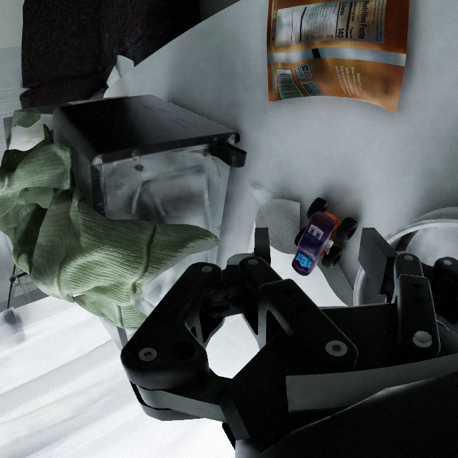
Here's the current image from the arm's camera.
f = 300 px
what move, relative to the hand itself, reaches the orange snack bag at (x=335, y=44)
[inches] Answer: right 1.4 inches, up 5.2 inches, forward 4.2 inches
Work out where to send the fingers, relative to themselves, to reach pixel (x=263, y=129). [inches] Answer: left 1.0 inches, up 1.8 inches, forward 8.6 inches
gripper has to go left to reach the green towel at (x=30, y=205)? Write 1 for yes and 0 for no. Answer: 1
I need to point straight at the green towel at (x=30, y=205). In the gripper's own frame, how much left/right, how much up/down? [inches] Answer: left 12.9 inches, down 0.9 inches
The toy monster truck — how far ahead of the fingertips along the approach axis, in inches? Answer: around 4.4 inches
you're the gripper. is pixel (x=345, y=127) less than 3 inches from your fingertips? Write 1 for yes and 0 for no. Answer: 0
